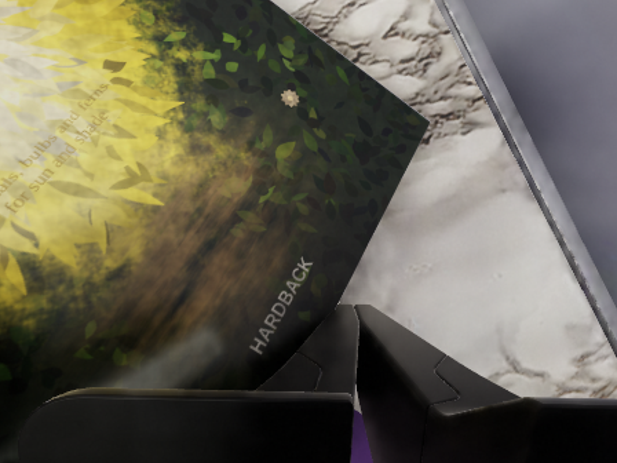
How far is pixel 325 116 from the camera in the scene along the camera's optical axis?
11.7 cm

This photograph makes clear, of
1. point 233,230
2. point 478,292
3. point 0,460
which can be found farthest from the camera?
point 478,292

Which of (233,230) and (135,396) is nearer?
(135,396)

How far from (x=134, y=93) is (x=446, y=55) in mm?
101

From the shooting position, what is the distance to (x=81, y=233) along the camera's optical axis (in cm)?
8.7

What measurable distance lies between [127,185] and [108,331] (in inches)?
1.22

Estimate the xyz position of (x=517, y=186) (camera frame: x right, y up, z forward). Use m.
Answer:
(0.072, 0.015, 0.151)

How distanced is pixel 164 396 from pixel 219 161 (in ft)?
0.243

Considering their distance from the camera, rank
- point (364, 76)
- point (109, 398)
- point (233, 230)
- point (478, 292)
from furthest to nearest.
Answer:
point (478, 292) → point (364, 76) → point (233, 230) → point (109, 398)

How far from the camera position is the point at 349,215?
110mm

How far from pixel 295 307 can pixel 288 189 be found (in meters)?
0.029

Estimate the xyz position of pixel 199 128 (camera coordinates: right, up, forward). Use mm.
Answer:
(-26, 24, 103)

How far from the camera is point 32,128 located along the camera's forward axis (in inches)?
3.54

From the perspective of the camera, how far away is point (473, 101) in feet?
0.486

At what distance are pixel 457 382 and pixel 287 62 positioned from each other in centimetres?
9.0

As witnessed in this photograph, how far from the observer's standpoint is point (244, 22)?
4.59 inches

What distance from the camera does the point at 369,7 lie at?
0.142m

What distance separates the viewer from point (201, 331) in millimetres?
89

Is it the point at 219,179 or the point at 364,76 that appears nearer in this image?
the point at 219,179

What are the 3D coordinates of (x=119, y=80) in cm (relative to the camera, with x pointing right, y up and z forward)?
(-4.3, 3.4, 10.0)

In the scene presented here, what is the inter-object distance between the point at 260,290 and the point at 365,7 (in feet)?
0.329

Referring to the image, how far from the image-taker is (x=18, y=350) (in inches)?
3.05

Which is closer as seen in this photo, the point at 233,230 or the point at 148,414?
the point at 148,414
